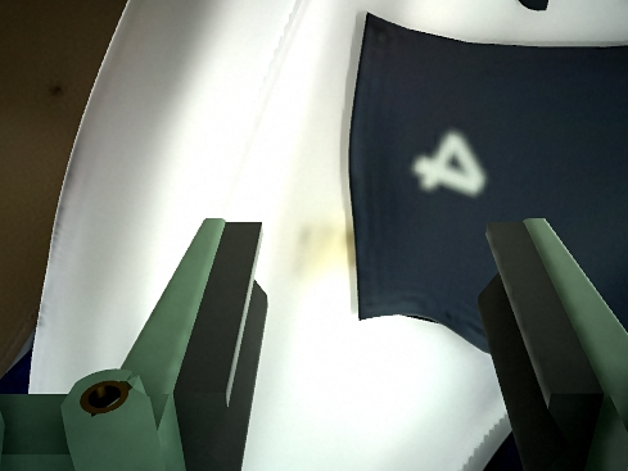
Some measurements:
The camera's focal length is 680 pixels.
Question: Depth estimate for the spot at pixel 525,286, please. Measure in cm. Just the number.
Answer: 11.7

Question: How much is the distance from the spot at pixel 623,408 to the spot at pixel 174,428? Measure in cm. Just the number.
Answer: 6.2

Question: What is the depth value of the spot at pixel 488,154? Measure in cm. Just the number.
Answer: 23.8

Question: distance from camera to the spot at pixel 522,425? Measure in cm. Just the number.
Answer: 11.2

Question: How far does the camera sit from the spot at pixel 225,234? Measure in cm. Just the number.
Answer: 13.5

